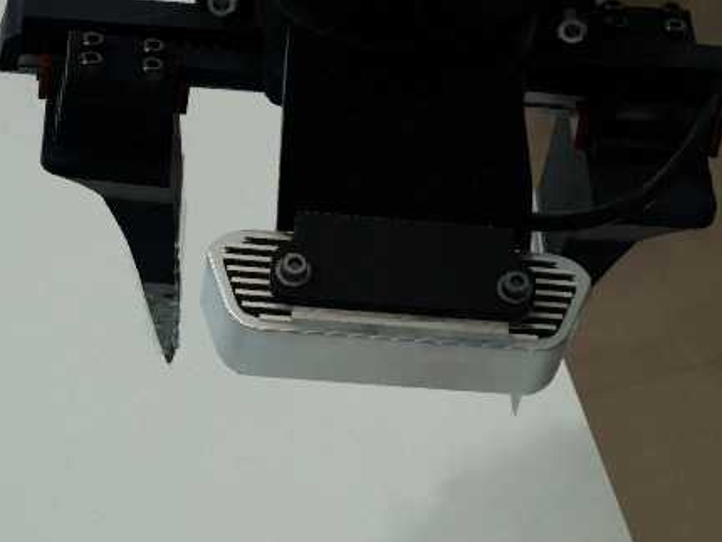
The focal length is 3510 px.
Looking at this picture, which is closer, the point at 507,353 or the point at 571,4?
the point at 507,353

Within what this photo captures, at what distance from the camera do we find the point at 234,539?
0.954 m

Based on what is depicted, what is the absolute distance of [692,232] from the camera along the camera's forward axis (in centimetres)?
202.3

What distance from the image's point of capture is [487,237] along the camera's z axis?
710mm

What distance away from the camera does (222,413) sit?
98.5 centimetres

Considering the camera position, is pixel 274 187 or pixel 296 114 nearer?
pixel 296 114

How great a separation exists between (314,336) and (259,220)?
33.4 centimetres

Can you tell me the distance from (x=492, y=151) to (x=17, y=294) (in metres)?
0.331

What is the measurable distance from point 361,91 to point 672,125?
84mm

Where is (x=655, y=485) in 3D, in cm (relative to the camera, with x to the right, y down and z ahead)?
(16.0, 11.6, 190.1)

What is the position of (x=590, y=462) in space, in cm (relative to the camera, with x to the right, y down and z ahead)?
(6.2, 5.2, 95.5)

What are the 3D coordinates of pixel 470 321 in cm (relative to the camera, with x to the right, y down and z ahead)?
(2.2, 1.0, 70.4)

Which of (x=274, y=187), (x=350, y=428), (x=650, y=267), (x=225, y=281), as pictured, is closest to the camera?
(x=225, y=281)

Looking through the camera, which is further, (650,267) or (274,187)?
(650,267)

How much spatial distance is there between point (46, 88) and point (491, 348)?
12.7 centimetres

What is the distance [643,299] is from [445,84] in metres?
1.267

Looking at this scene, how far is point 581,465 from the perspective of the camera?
0.954 meters

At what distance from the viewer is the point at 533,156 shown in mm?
2082

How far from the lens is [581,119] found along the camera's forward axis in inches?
30.57

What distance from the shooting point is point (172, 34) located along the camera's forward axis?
771mm

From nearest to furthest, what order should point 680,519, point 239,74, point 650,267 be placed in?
point 239,74 → point 680,519 → point 650,267

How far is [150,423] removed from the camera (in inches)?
38.83
